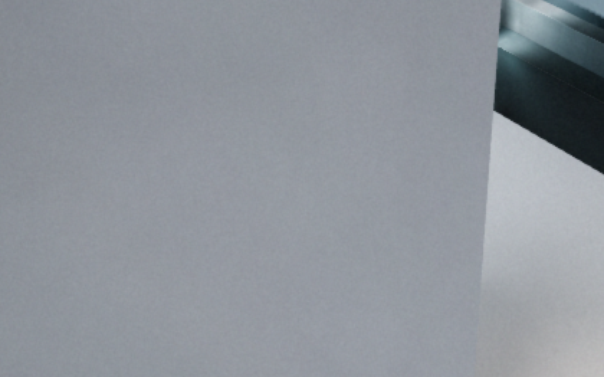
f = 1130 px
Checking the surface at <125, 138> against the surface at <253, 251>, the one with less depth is the surface at <125, 138>.
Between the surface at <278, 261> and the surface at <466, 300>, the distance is 5.9 inches.
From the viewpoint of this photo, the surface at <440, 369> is 23.9 inches away.
